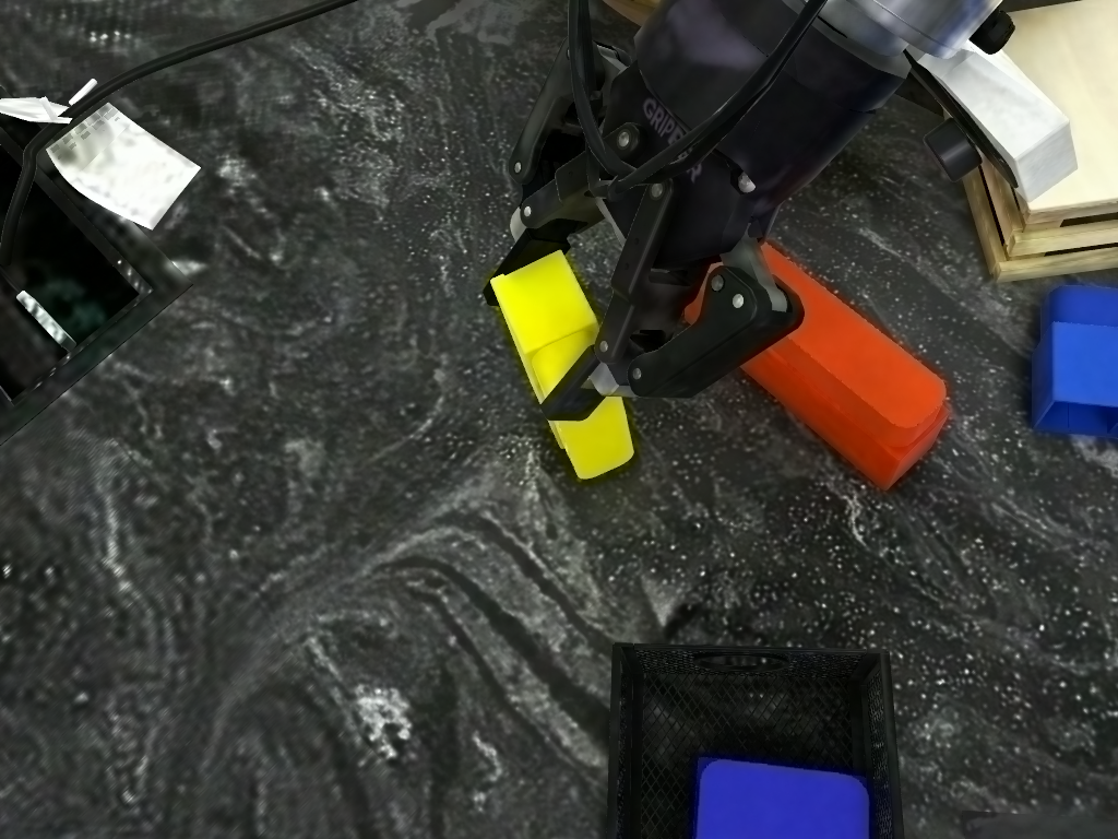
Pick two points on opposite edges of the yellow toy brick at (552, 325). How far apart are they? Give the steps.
Real size ≈ 3.4 cm
Opposite edges: (514, 342), (591, 309)
Apparent size = √((591 − 514)² + (342 − 309)²) = 84 px
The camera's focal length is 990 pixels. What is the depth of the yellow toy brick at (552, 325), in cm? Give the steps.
Distance from the camera = focal length × real size ÷ apparent size = 990 × 3.4 ÷ 84 = 40.1 cm
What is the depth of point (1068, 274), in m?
0.470
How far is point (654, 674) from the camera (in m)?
0.422
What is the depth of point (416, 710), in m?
0.431
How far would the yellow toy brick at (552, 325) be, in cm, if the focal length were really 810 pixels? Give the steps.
Distance from the camera = focal length × real size ÷ apparent size = 810 × 3.4 ÷ 84 = 32.8 cm
